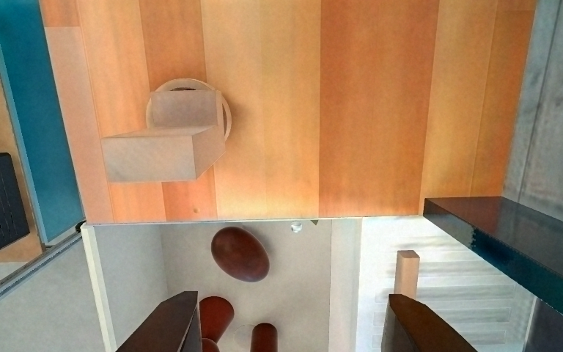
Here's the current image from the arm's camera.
Input: Tell me the distance between the camera and the dark brown egg at 245,257.
Output: Roughly 0.240 m
Input: Tell me the distance from the viewpoint to the spot at pixel 308,173.
Output: Roughly 0.168 m
Input: Guess how far the thin light wooden stick at 401,287 is from the lens.
Output: Roughly 0.176 m
Input: Looking at this photo, is the spot at pixel 138,229 or the spot at pixel 495,0 farther from where the picture was taken?
Output: The spot at pixel 138,229
Input: Compute the depth of the spot at pixel 65,116 in camera coordinates.
Output: Roughly 0.157 m
Input: distance from camera to the spot at pixel 90,121?
Output: Roughly 0.158 m
Input: Depth to the spot at pixel 438,153, please.
Output: Roughly 0.166 m
